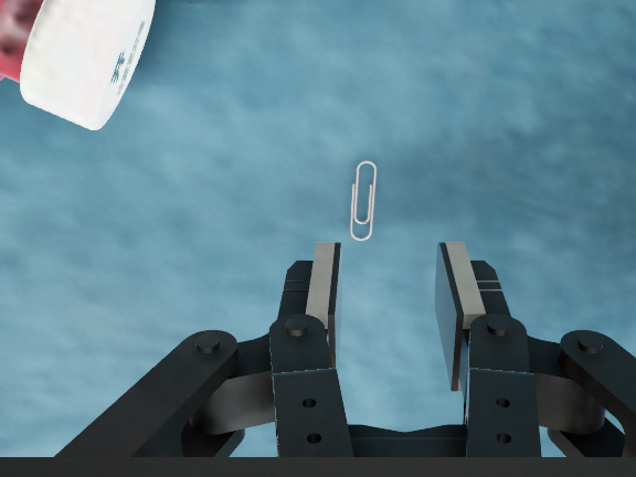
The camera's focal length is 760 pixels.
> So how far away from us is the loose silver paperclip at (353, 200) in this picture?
248 mm.
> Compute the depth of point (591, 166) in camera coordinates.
240 mm.
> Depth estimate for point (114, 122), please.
241 mm.
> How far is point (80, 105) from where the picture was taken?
187 mm.
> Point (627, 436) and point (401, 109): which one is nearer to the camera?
Point (627, 436).
